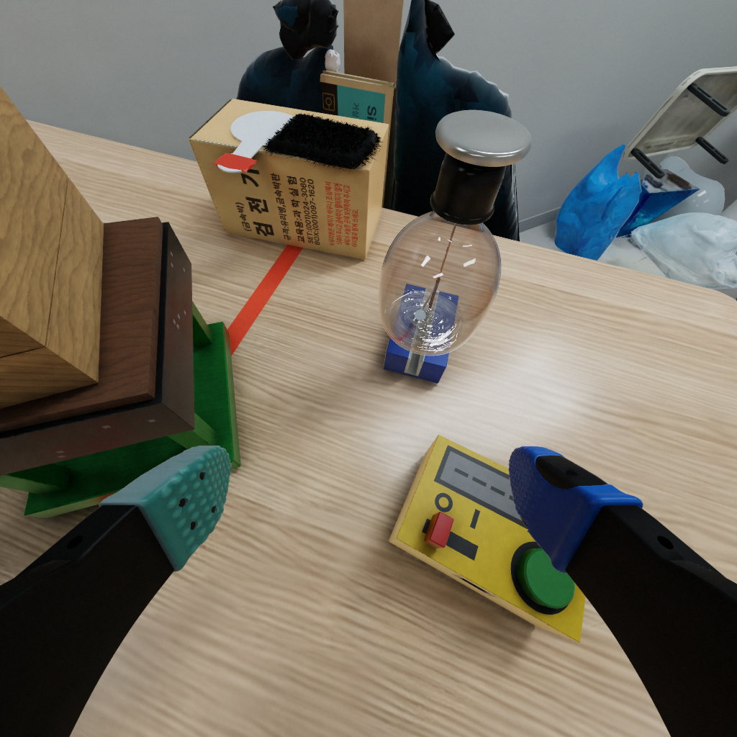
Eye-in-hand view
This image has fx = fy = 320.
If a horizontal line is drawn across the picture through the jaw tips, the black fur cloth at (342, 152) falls above it.
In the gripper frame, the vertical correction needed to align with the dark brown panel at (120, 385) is 0.6 cm up.
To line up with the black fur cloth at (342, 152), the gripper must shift left.
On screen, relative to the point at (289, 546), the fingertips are higher.
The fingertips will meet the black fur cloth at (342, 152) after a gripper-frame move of 2.3 cm left, 10.3 cm up and 24.8 cm forward.
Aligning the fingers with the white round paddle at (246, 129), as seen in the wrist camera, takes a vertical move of 12.4 cm up.
